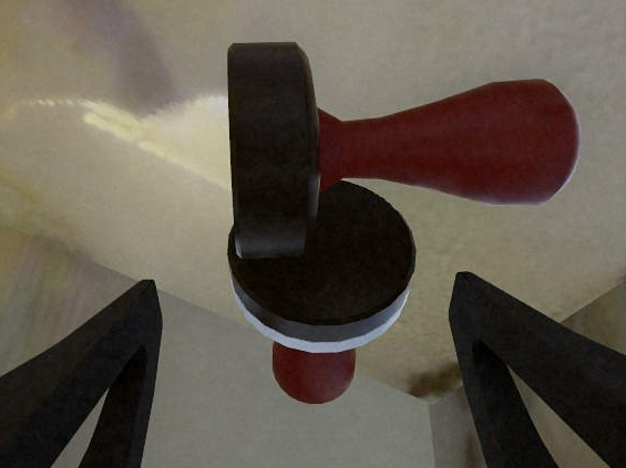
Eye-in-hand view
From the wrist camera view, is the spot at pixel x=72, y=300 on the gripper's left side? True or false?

True

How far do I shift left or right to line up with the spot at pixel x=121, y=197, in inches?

2.0 left

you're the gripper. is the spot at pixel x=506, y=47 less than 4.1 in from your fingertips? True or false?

True

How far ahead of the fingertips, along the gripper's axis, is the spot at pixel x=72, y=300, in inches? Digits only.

1.0

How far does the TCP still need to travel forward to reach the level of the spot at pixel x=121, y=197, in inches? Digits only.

1.5

